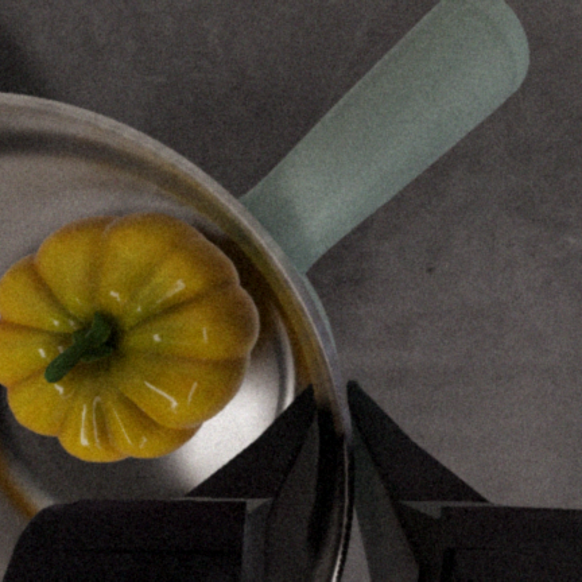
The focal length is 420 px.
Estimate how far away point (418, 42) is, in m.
0.11
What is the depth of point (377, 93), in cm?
10.5
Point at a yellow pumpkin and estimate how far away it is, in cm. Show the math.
Pixel: (104, 329)
Edges: (39, 247), (202, 425)
Apparent size = sqrt((202 - 39)**2 + (425 - 247)**2) = 241 px
True size ~ 7.1 cm
Distance = focal length * true size / apparent size = 420 * 7.1 / 241 = 12.4 cm
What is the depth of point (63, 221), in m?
0.16
